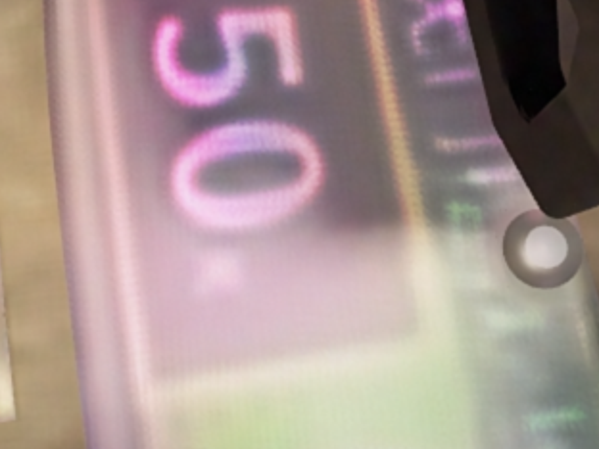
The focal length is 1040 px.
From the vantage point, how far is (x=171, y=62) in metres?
0.143

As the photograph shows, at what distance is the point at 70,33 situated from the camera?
0.466 feet

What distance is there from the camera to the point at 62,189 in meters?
0.138

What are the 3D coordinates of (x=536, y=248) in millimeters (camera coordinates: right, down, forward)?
(31, 3, 140)

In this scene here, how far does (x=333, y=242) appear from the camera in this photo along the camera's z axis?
0.141 m

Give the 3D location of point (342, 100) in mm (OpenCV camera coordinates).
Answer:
(6, -17, 144)

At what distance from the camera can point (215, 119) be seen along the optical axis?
14.2cm

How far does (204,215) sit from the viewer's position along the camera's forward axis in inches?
5.49

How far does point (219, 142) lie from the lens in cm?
14.1

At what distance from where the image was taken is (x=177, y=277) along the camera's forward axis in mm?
138

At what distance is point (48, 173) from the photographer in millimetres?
141

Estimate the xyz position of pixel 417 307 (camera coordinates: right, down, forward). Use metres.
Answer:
(0.015, 0.011, 0.141)
